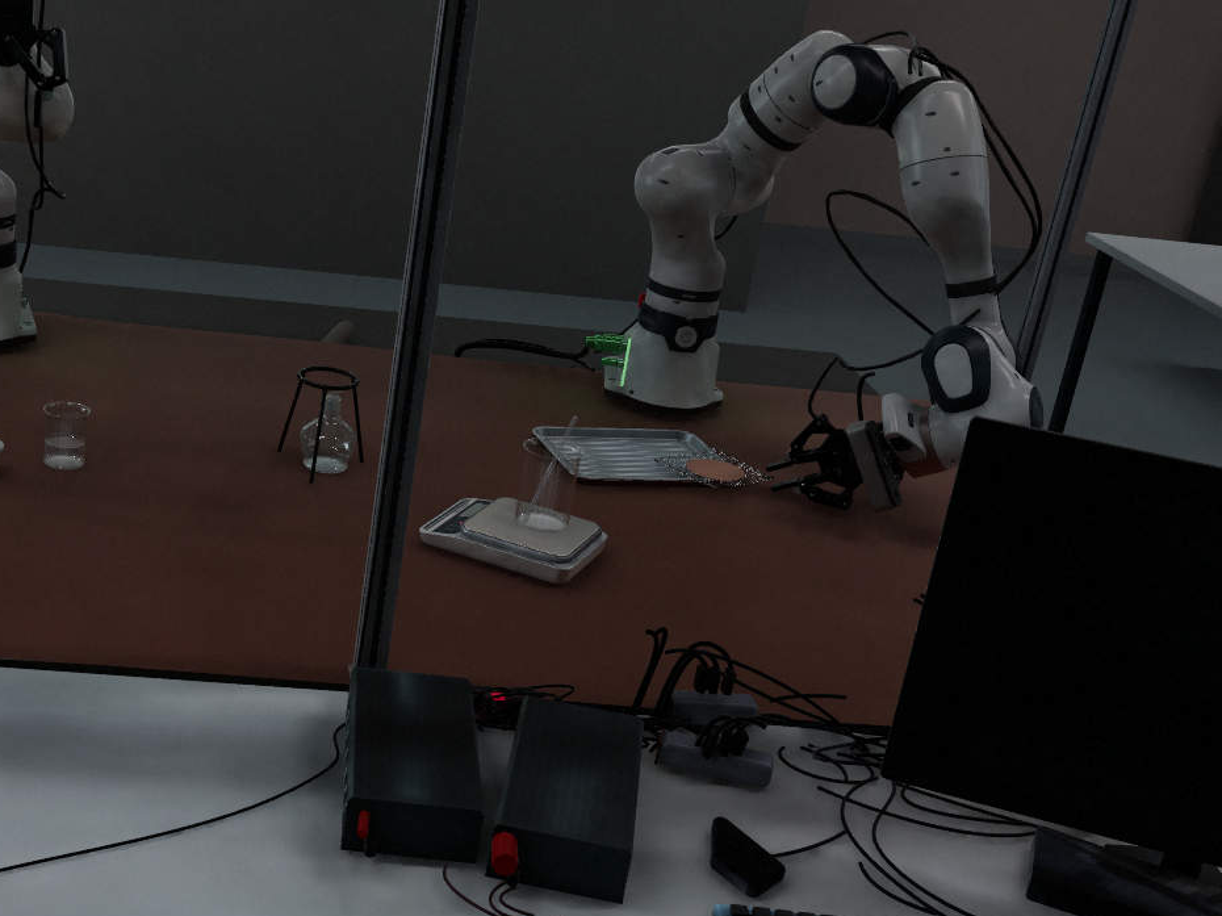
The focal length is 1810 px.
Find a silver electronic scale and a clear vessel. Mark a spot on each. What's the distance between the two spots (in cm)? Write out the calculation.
Silver electronic scale: pixel (499, 547), depth ≈ 215.8 cm
Clear vessel: pixel (538, 479), depth ≈ 215.8 cm
Difference across the image ≈ 9.3 cm
Depth difference = 215.8 − 215.8 = 0.0 cm
Distance = √(difference across the image² + depth difference²) = √(9.3² + 0.0²) = 9.3 cm
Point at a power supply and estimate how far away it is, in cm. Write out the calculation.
Location: (397, 779)
Edges: (344, 761), (479, 768)
Apparent span = √((479 − 344)² + (768 − 761)²) = 135 px
Real span ≈ 12.1 cm
Depth = focal length × real span / apparent span = 1810 × 12.1 / 135 = 162.2 cm
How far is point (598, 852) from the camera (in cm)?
153.2
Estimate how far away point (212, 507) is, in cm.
223.2
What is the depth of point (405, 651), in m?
1.93
